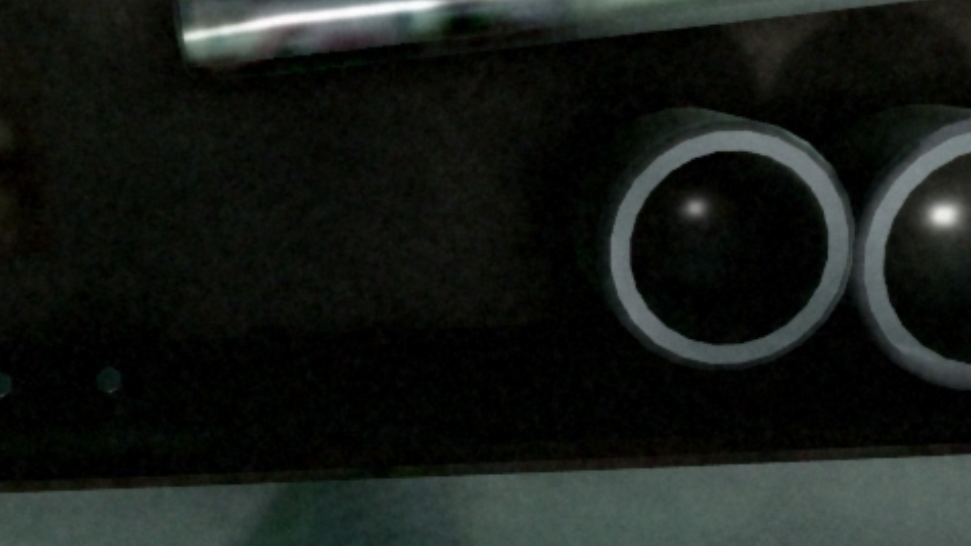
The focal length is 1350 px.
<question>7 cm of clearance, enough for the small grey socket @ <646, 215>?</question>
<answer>Yes.</answer>
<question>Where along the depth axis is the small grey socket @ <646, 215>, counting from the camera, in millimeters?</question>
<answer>146 mm.</answer>
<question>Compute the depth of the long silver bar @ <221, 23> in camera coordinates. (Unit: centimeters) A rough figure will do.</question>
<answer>15 cm.</answer>
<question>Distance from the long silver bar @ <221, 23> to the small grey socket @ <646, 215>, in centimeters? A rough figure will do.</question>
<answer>5 cm.</answer>
